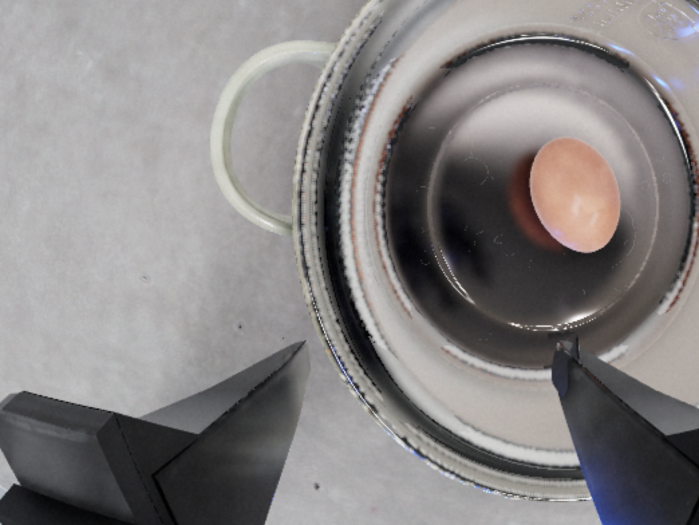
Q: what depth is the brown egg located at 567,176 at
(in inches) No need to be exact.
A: 8
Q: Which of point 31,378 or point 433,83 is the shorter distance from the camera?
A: point 433,83
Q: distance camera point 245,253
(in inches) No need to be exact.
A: 12
